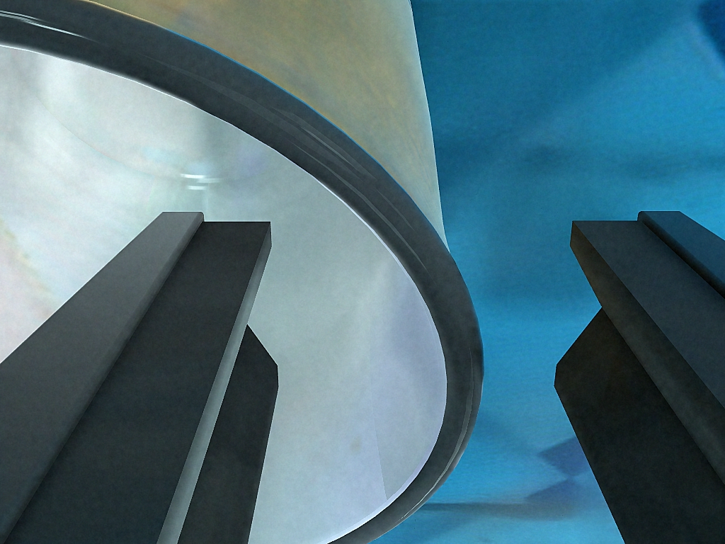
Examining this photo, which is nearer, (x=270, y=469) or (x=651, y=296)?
(x=651, y=296)

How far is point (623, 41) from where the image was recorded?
135mm

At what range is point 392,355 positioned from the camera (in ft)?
0.307

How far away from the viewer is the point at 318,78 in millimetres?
59

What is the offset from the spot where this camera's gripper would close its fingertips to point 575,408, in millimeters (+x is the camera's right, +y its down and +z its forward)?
(17, 11, -5)

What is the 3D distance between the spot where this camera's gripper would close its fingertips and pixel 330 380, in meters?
0.026

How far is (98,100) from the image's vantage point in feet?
0.448

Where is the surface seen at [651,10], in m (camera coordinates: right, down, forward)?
(0.051, -0.046, 0.132)

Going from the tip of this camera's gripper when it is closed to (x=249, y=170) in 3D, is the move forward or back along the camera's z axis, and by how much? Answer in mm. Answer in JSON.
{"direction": "forward", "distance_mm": 60}

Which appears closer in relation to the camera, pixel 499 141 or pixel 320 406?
pixel 320 406

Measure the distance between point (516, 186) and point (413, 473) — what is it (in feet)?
0.294

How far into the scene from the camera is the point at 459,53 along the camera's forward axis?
13.7 centimetres

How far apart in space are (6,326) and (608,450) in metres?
0.091

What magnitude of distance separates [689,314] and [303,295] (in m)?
0.075

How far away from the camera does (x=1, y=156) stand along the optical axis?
0.131 metres

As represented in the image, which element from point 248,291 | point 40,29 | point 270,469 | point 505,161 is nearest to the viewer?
point 40,29

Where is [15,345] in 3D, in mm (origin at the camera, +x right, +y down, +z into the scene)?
(-54, 11, 116)

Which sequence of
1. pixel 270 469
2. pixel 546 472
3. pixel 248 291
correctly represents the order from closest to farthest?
1. pixel 248 291
2. pixel 270 469
3. pixel 546 472

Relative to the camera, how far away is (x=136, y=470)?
0.042 metres

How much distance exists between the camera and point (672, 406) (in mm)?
65

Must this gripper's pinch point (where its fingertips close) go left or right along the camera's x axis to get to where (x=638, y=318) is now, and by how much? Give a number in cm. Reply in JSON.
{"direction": "right", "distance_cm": 1.7}

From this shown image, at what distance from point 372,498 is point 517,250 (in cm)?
9.4

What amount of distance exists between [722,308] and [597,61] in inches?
3.47

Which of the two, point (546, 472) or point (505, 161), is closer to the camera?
point (505, 161)

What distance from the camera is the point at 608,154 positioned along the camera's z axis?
0.153m

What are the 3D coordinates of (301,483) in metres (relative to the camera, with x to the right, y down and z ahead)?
(-0.008, 0.028, 0.100)

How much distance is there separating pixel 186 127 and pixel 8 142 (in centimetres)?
3.1
